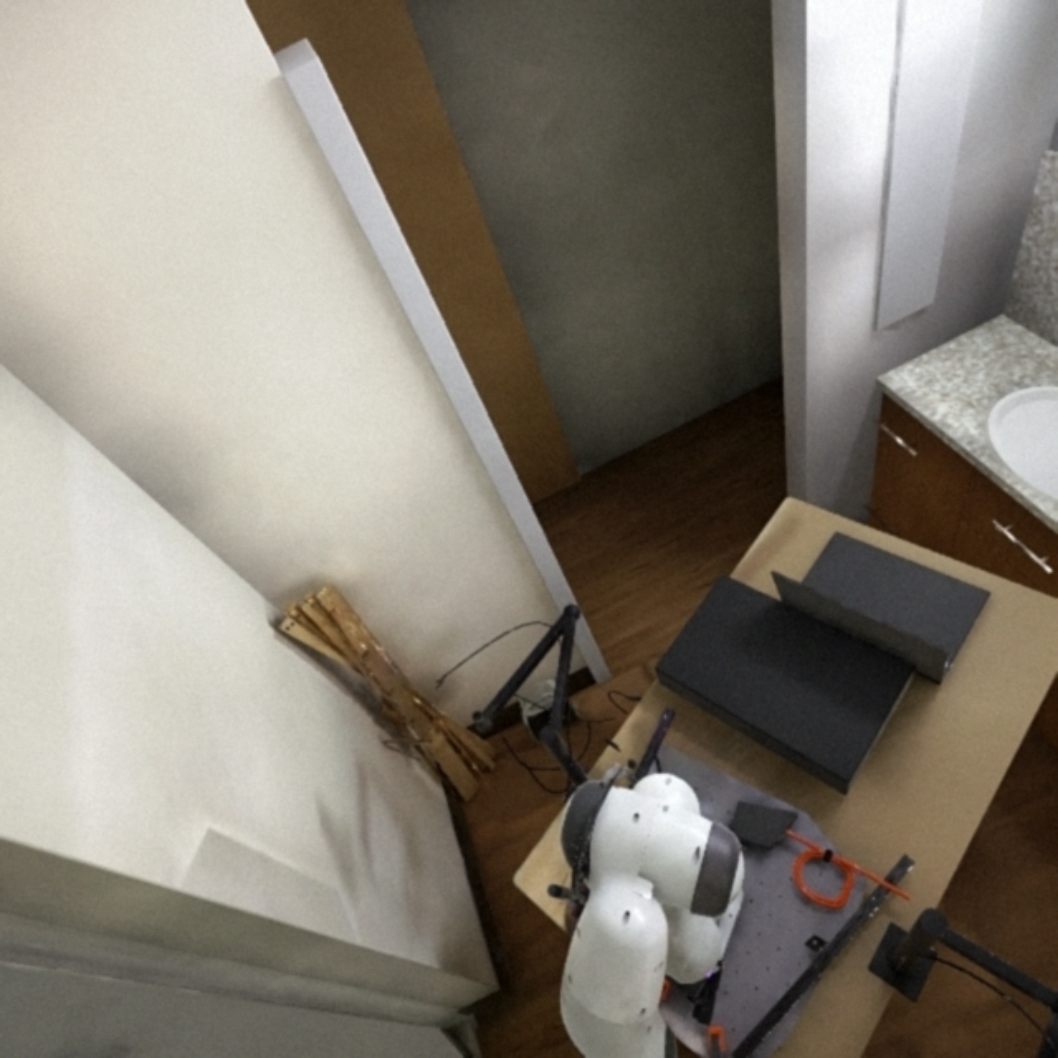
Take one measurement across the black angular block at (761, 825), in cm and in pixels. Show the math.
Physical size ≈ 8.1 cm
Endpoints: (755, 846), (768, 806)
Apparent size = √((768 − 755)² + (846 − 806)²) = 42 px
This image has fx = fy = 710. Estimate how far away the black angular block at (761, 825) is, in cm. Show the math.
Depth = focal length × physical size ÷ apparent size = 710 × 8.1 ÷ 42 = 136.9 cm
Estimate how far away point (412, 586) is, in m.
1.924
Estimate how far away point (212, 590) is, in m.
1.517
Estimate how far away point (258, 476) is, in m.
1.516
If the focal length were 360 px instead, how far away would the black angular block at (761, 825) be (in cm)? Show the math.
Depth = focal length × physical size ÷ apparent size = 360 × 8.1 ÷ 42 = 69.4 cm
